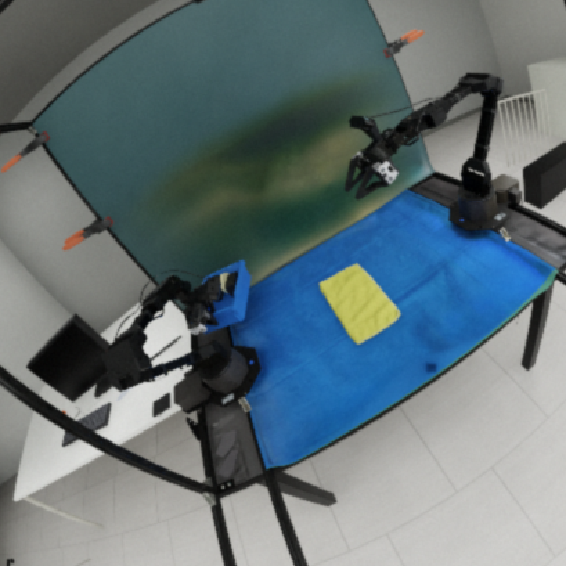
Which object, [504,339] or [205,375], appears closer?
[205,375]

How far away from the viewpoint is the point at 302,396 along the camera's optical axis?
0.722 m

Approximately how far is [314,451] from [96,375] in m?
1.153

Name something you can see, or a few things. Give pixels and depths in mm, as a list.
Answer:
- screen (74,372): 1188 mm
- yellow towel (361,296): 857 mm

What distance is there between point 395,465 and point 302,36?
1678mm

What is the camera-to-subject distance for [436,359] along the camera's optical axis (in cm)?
60.8

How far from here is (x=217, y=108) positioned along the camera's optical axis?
858 millimetres

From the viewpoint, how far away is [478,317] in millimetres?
618

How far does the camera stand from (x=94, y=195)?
0.877 m

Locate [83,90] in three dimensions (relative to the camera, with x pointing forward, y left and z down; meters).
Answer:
(0.696, 0.642, -0.614)

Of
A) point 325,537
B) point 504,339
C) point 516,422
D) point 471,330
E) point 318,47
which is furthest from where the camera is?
point 504,339

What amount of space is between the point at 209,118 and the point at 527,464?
1.709 m

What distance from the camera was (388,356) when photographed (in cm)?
68.2

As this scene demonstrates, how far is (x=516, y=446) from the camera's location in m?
0.839

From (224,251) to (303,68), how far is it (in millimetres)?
709

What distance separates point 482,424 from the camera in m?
0.994

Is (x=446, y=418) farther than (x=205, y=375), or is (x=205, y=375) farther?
(x=446, y=418)

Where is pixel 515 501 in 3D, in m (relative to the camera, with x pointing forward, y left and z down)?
(0.689, -0.858, 0.815)
